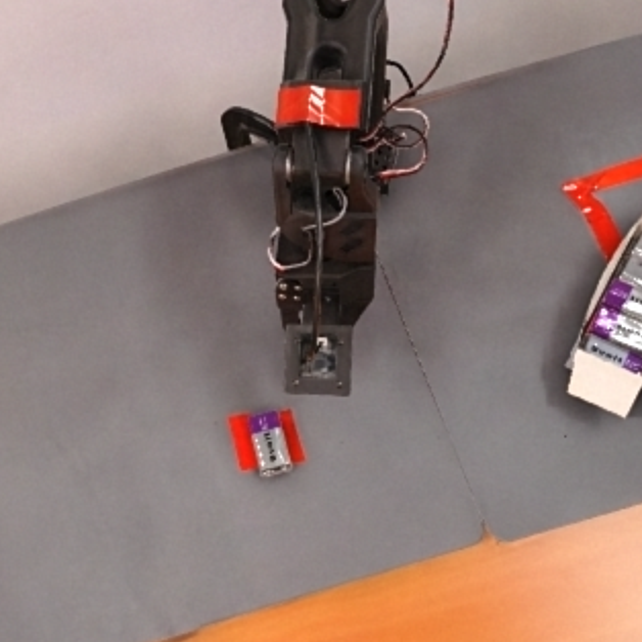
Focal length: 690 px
Relative to the camera, the surface at column 246, row 9 sits at a depth of 28 inches.
When the surface at column 160, row 238 and the surface at column 309, row 371 are compared by camera distance, the farther is the surface at column 160, row 238.
The distance of the surface at column 309, row 371 from the surface at column 160, row 238 is about 10 inches.
